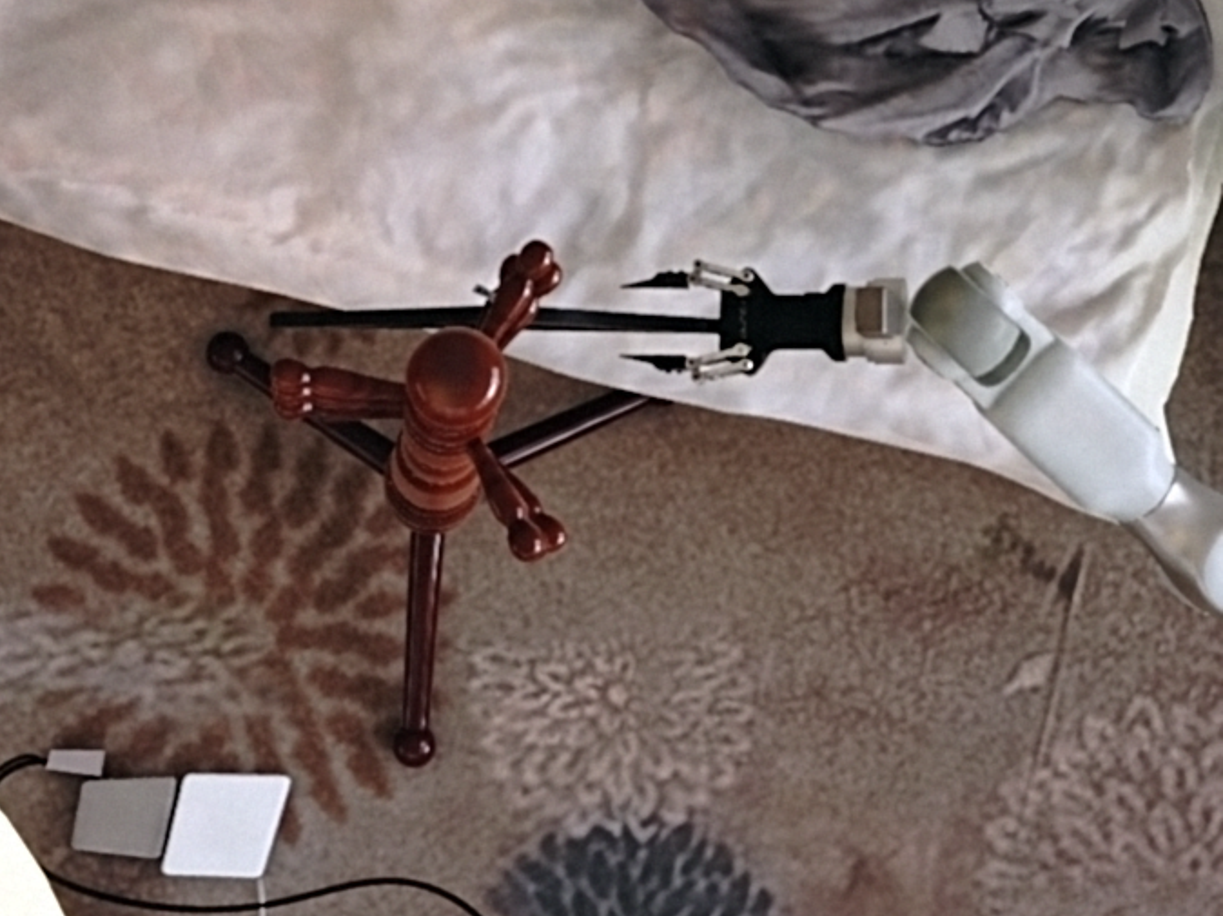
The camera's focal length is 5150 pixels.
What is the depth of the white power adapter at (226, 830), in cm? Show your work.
Actual size ~ 11.0 cm
Endpoints: (224, 875), (229, 774)
Apparent size = sqrt((229 - 224)**2 + (875 - 774)**2) = 101 px
Depth = focal length * actual size / apparent size = 5150 * 11.0 / 101 = 560.9 cm
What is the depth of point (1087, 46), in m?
5.147
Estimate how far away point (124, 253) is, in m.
5.228
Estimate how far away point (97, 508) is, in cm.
571.6
